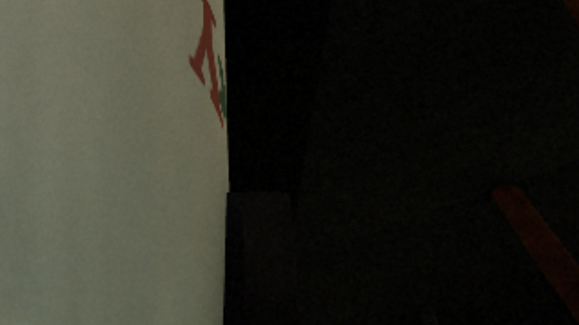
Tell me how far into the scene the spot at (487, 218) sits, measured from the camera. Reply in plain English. Looks like 1.74m.
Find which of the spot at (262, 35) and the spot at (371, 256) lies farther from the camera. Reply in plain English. The spot at (371, 256), by depth.
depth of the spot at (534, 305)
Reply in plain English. 1.95m, roughly.
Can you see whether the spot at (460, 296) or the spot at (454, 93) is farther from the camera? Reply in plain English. My answer is the spot at (460, 296).
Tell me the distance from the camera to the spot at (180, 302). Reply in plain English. Roughly 0.11m from the viewpoint.
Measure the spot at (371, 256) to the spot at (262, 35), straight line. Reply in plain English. 1.56m
